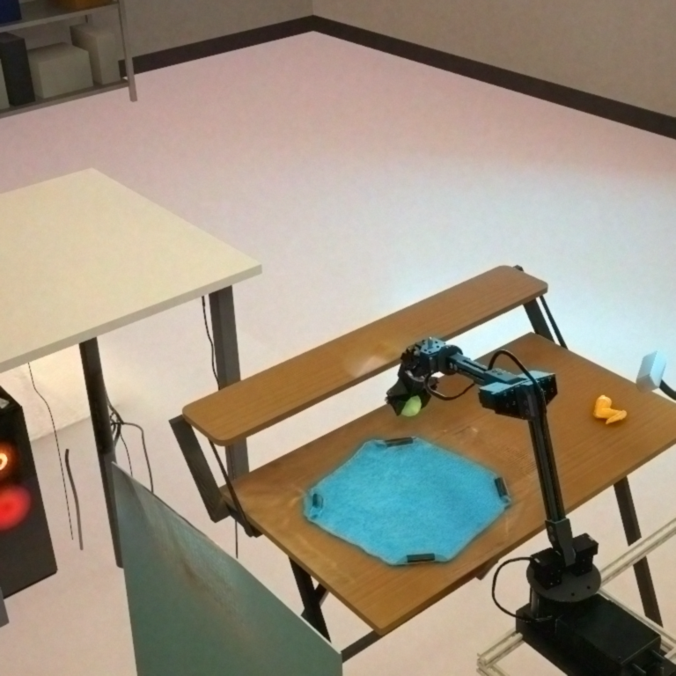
Report the depth value at the point at column 593, row 607. Give it in feet.
Answer: 5.2 ft.
Does the point at column 145, row 258 lie farther from the camera than the blue cloth near column 367, row 502? True or false?
Answer: True.
Less than 16 ft between the lens and the chicken wing near column 599, row 408? True or false?
Answer: True.
Work out how far the point at column 361, row 329 is from the camera's viewpoint. Give it in feet.
Answer: 6.7 ft.
Estimate how far the chicken wing near column 599, row 408 lies from the point at column 645, row 433 in the physical scene. Give it in feet.
Answer: 0.3 ft.
